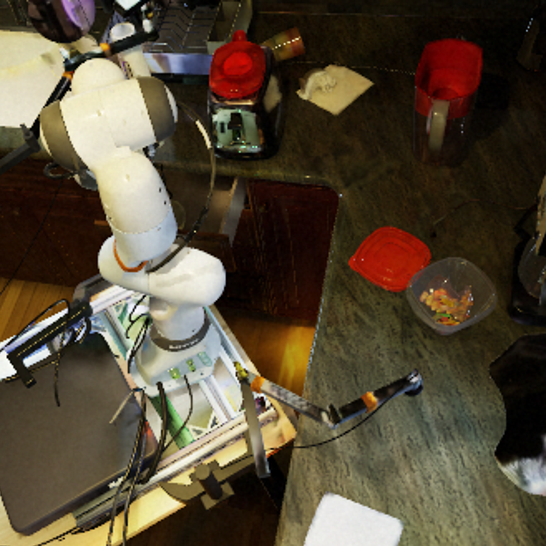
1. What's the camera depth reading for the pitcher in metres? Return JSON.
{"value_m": 1.47}
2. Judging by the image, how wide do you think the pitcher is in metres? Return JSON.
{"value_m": 0.14}
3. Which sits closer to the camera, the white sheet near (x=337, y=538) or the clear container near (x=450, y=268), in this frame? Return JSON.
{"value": "white sheet"}
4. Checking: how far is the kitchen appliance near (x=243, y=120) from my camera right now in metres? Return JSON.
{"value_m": 1.67}
